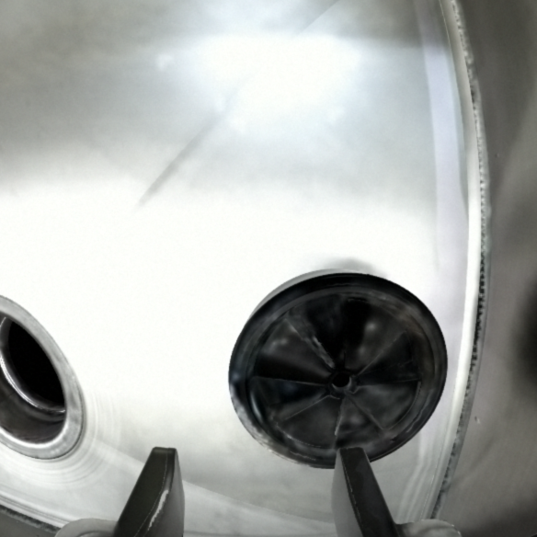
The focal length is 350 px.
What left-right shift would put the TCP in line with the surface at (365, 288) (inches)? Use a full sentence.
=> To be in line with the surface at (365, 288), the fingertips should slide 1.5 inches to the right.
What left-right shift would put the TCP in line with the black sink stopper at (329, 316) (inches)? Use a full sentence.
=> To be in line with the black sink stopper, the fingertips should slide 1.1 inches to the right.
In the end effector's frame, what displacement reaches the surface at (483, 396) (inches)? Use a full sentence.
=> The hand-frame displacement from the fingertips to the surface at (483, 396) is 4.2 inches to the right, 0.7 inches down and 2.1 inches forward.
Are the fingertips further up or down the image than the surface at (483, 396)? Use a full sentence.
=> The fingertips are further down in the image.
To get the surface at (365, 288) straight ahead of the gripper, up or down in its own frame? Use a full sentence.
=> To aim directly at the surface at (365, 288), the end effector must shift, in its own frame, up.
